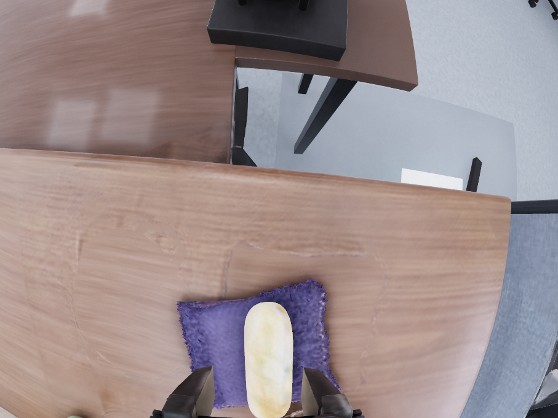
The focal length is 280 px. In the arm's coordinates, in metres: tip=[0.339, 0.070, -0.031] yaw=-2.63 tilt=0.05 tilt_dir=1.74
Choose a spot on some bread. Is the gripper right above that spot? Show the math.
Bread: pixel (263, 399)
Where the gripper would land: (257, 363)
Gap right in the image ≈ 0.004 m
Gap up in the image ≈ -0.032 m
Image right, in the arm's axes = (cos(yaw), sin(yaw)) = (cos(-2.63), sin(-2.63)) = (-0.872, -0.490)
Image up, in the arm's axes = (-sin(yaw), cos(yaw)) = (0.490, -0.872)
Move = gap right × image right + gap up × image up = 0.004 × (-0.872, -0.490) + (-0.032) × (0.490, -0.872) = (-0.019, 0.026) m
Goal = tip + move = (0.339, 0.070) + (-0.019, 0.026) = (0.320, 0.096) m
Length of the move = √((-0.019)² + 0.026²) = 0.032 m
Lined up (within 0.02 m)? 0.032 ≥ 0.02, so no
